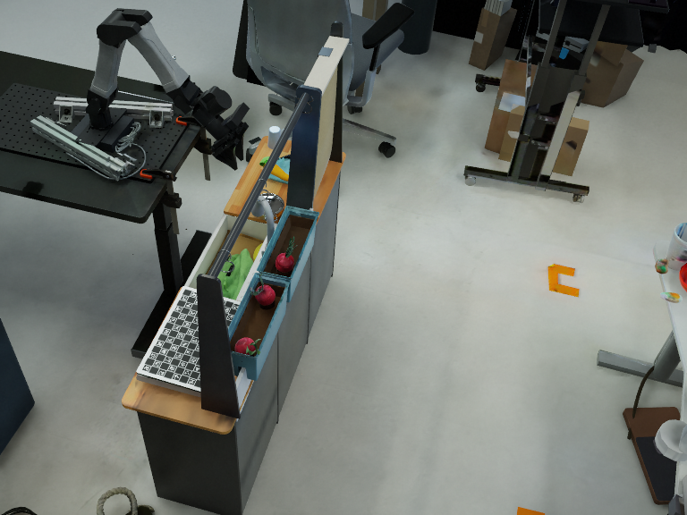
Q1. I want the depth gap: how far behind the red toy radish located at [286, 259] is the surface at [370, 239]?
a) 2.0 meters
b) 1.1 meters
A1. b

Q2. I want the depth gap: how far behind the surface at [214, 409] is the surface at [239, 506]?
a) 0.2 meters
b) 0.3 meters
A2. b

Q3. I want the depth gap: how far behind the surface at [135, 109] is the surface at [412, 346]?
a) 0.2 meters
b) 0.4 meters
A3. b

